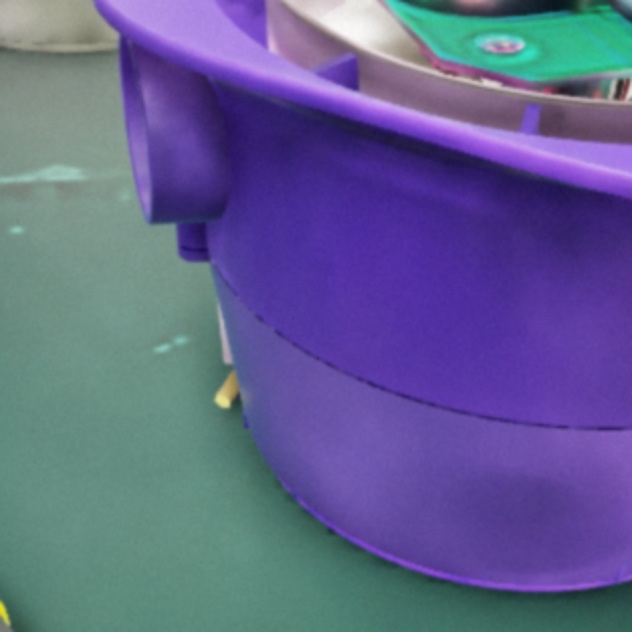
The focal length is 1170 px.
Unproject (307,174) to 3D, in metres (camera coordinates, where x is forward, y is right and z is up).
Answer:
(0.170, -0.001, 0.020)

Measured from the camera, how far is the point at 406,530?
0.208 metres

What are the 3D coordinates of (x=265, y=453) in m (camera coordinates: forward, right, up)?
(0.233, -0.010, -0.028)

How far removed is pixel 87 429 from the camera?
0.815 feet

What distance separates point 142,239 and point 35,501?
0.316 ft

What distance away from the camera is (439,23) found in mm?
184

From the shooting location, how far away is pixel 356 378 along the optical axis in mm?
186

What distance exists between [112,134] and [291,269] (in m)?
0.184

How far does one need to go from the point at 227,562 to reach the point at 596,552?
69 mm

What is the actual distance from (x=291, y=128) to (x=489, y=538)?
0.081 metres

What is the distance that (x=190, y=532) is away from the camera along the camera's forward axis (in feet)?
0.739

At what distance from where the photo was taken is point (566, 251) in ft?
0.519

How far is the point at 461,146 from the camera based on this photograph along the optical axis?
0.148 metres

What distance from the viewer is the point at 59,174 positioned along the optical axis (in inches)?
13.10

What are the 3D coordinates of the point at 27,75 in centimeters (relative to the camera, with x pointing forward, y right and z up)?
(38.1, -9.2, 7.6)

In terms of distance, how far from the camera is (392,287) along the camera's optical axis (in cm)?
17.1
